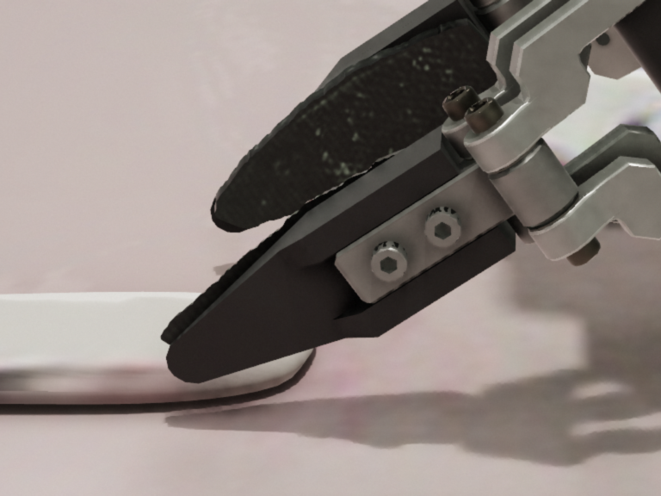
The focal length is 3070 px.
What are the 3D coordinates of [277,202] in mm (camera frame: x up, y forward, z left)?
(8, 546, 9)

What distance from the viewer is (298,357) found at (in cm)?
51.1

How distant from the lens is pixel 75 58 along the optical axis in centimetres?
67.7

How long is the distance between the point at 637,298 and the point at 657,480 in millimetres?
73

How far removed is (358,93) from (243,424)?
71 mm

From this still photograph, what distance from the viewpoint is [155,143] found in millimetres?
624

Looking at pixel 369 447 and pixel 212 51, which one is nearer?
pixel 369 447

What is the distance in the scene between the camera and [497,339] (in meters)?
0.52

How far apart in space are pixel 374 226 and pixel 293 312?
0.87 inches

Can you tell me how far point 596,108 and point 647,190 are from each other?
176mm

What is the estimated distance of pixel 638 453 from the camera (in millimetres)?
481

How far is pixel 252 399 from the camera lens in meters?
0.51

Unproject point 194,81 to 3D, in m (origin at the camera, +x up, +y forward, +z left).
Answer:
(0.036, 0.660, 0.029)

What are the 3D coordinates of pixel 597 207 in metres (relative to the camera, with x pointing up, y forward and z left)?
(0.006, 0.454, -0.040)

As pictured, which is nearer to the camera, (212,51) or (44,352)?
(44,352)

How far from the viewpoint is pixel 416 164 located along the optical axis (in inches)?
18.24

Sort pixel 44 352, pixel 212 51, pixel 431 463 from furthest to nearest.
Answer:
1. pixel 212 51
2. pixel 44 352
3. pixel 431 463

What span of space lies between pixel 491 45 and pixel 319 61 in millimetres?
207

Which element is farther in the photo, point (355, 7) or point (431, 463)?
point (355, 7)

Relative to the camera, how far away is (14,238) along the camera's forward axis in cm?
57.7

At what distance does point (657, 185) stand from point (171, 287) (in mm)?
124

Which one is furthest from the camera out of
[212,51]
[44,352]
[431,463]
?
[212,51]

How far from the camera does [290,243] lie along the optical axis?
47.3 cm
